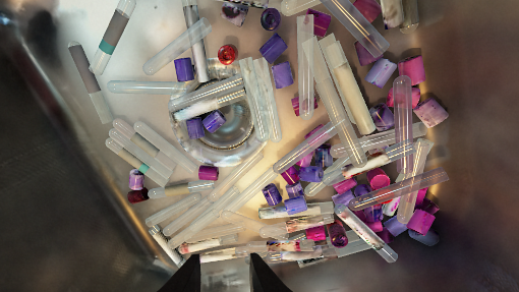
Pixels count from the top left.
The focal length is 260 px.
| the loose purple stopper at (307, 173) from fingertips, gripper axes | 3.1 inches right, then 0.5 inches down, then 5.5 inches forward |
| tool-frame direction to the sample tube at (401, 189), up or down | down |
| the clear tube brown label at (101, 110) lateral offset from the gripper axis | 4.9 inches left |
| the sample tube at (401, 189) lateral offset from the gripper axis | 5.8 inches right |
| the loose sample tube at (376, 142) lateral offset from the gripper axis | 4.9 inches right |
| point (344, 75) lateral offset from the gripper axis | 3.6 inches right |
